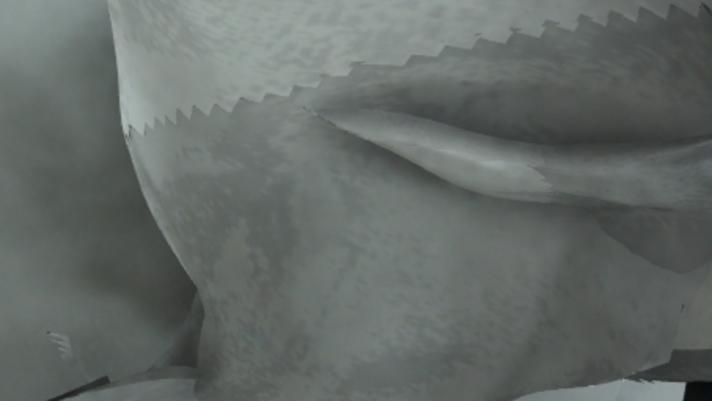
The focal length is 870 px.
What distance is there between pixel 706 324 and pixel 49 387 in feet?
0.478

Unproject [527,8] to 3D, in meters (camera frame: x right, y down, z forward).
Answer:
(0.014, -0.016, 0.074)

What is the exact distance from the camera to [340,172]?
3.79 inches

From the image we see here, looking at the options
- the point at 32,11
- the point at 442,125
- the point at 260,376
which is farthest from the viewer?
the point at 32,11

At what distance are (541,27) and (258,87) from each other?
0.100 ft

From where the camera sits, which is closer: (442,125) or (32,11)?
(442,125)

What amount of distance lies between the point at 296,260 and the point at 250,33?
0.029 metres

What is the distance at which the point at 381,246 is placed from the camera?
97 mm

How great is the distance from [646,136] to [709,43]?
11mm

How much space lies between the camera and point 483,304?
3.68 inches

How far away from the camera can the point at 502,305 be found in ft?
0.303

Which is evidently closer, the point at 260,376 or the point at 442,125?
the point at 442,125

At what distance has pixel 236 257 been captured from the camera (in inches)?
4.23

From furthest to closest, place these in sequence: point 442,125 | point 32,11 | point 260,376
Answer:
point 32,11, point 260,376, point 442,125

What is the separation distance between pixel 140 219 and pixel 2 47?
0.041 metres

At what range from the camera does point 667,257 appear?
0.078m

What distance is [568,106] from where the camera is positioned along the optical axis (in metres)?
0.081

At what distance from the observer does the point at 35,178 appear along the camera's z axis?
163 millimetres

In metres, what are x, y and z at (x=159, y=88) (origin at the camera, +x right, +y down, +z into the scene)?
(-0.023, -0.013, 0.098)

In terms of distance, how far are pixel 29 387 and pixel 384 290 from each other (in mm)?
117

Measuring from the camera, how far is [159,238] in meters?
0.161

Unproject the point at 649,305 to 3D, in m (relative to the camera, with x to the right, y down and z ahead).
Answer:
(0.026, 0.009, 0.079)
